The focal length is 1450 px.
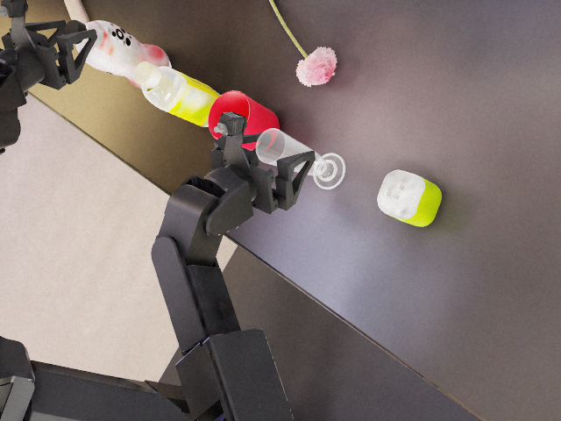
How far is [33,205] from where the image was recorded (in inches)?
133.10

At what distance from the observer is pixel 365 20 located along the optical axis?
2.052 meters

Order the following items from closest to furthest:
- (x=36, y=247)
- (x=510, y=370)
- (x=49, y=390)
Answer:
1. (x=49, y=390)
2. (x=510, y=370)
3. (x=36, y=247)

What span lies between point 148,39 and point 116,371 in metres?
1.076

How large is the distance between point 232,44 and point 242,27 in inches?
1.13

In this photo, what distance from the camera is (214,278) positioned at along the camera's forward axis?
1.829 metres

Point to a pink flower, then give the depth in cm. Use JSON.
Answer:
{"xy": [316, 59], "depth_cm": 201.9}

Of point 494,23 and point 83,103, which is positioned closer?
point 494,23

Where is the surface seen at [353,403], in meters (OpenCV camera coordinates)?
(0.126, 0.332, 2.504)

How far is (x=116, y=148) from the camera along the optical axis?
226.3cm

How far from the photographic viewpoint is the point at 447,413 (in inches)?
94.57

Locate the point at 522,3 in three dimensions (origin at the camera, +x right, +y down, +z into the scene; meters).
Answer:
(0.321, -0.274, 1.918)

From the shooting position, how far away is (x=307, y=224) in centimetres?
203.5

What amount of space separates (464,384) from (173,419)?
15.58 inches

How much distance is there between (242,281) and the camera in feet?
8.819

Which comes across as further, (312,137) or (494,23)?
(312,137)

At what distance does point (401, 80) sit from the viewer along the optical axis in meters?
1.999

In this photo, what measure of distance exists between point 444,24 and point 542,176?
27.0 centimetres
